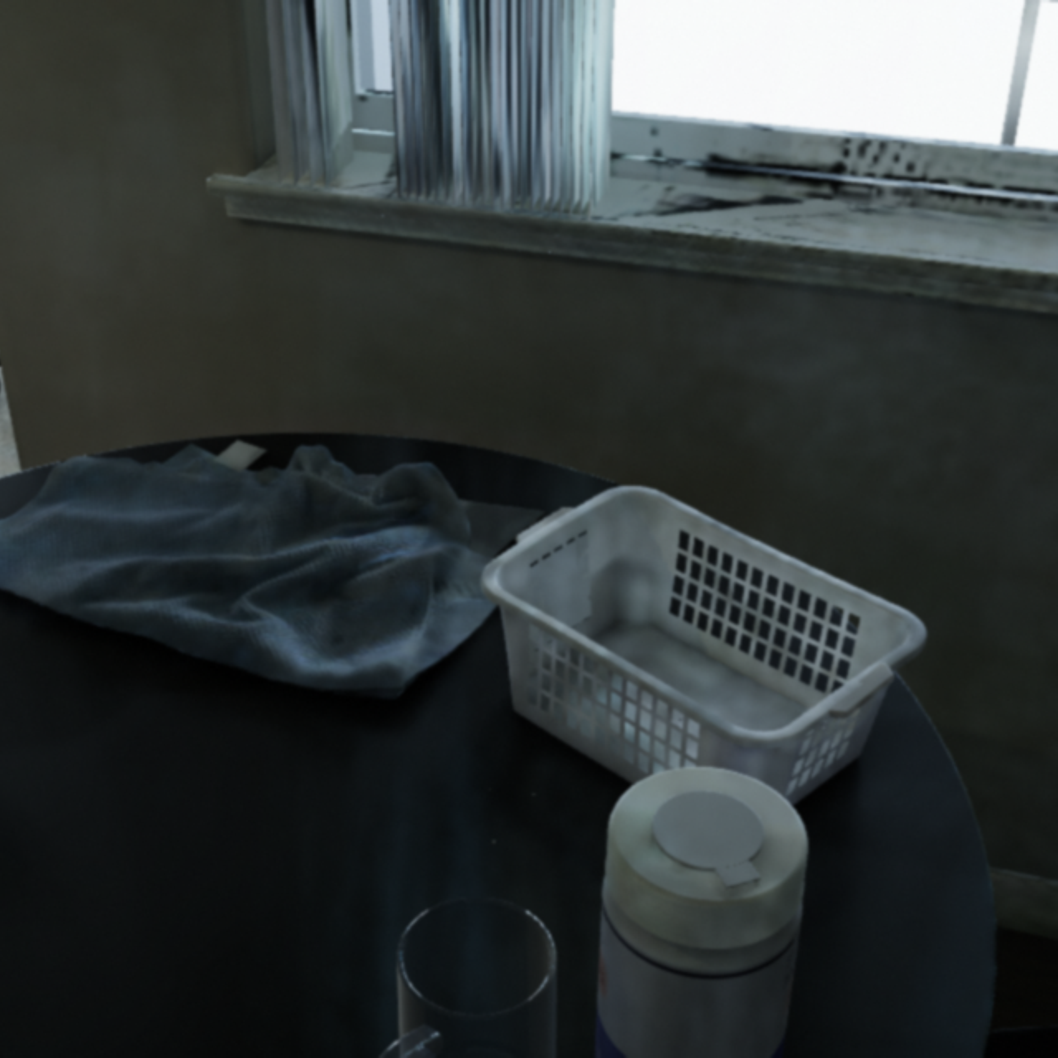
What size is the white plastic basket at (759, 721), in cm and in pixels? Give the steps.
True size ≈ 30.4 cm
Opposite edges: (489, 562), (864, 742)
Apparent size = sqrt((864 - 489)^2 + (742 - 562)^2) = 416 px
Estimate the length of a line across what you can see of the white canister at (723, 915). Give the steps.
True size ≈ 10.7 cm
Opposite edges: (602, 910), (801, 919)
Apparent size = sqrt((801 - 602)^2 + (919 - 910)^2) = 199 px
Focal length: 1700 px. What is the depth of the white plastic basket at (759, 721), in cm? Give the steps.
Distance from the camera = focal length * true size / apparent size = 1700 * 30.4 / 416 = 124.2 cm
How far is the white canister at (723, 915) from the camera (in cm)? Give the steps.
Distance from the camera = focal length * true size / apparent size = 1700 * 10.7 / 199 = 91.4 cm
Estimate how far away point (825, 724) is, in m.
1.180
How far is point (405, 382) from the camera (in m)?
1.970
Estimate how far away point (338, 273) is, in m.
1.919
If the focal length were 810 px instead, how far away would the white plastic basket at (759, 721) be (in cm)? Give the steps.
Distance from the camera = focal length * true size / apparent size = 810 * 30.4 / 416 = 59.2 cm
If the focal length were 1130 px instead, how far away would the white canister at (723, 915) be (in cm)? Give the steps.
Distance from the camera = focal length * true size / apparent size = 1130 * 10.7 / 199 = 60.8 cm
